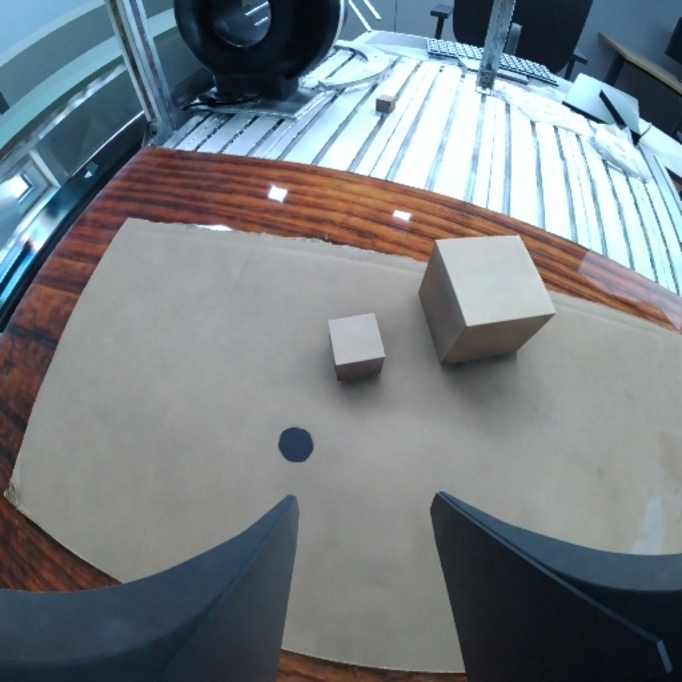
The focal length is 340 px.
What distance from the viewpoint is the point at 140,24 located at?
226mm

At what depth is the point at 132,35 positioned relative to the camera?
0.732ft

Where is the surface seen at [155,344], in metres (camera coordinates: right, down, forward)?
(-0.138, 0.002, 0.230)

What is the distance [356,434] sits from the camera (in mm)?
203

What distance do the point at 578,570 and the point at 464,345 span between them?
0.539 feet

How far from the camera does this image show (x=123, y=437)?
0.660 ft

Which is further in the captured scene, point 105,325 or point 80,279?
point 80,279

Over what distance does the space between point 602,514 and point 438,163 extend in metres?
0.373

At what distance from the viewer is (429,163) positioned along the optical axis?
32.5 cm

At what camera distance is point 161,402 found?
21.2cm

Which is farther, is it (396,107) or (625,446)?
(396,107)

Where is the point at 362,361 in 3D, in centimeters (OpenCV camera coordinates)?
(1.2, 1.2, 19.4)

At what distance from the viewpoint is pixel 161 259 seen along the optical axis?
263 millimetres

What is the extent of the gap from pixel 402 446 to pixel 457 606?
5.05 inches

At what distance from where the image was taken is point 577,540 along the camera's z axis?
0.166 meters

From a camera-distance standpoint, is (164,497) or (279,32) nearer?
(164,497)

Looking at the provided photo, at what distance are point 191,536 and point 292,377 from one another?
12.3cm
